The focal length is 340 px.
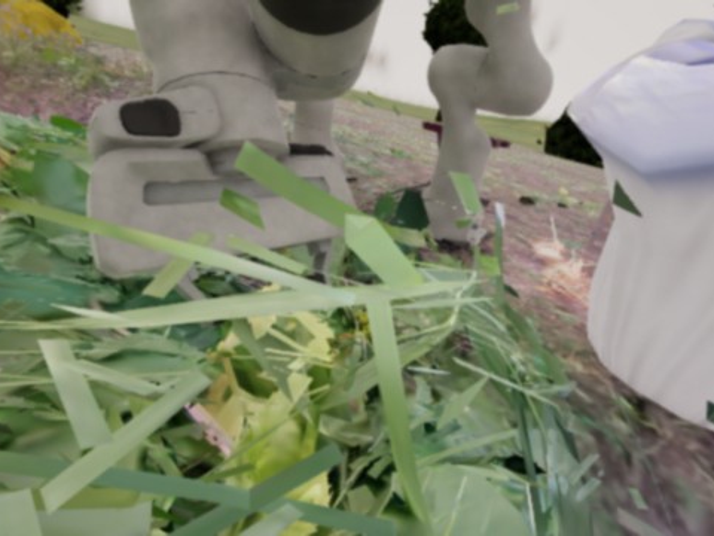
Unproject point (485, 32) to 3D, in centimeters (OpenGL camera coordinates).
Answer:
(22.5, 40.7, -57.0)

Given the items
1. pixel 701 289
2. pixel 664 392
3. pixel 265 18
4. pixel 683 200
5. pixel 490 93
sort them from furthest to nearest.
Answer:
pixel 490 93 → pixel 664 392 → pixel 701 289 → pixel 683 200 → pixel 265 18

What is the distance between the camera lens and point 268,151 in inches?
10.87

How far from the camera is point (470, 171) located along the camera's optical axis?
2.311ft

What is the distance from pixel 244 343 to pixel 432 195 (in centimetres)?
63.1

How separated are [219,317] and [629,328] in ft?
1.520

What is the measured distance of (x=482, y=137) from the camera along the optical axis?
2.249 ft

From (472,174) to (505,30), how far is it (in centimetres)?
25.4

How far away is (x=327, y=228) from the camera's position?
31.1cm

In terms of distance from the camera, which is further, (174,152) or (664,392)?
(664,392)

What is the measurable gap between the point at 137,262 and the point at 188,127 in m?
0.092

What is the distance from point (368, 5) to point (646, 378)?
47.8cm

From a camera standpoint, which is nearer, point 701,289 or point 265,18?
point 265,18

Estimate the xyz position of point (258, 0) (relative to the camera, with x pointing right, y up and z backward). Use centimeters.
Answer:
(-6.2, 17.2, -22.8)

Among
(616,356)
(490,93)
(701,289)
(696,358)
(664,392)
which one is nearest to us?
(701,289)

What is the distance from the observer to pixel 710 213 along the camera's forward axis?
255mm

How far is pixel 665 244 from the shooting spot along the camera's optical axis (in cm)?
30.3

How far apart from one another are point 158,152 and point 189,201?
34mm

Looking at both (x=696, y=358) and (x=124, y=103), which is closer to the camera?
(x=124, y=103)

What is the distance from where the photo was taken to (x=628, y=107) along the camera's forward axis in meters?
0.255

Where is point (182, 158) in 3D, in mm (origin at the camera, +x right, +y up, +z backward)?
(-112, 72, -237)

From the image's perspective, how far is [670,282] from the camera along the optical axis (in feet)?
1.036

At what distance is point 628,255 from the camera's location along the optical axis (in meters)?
0.344
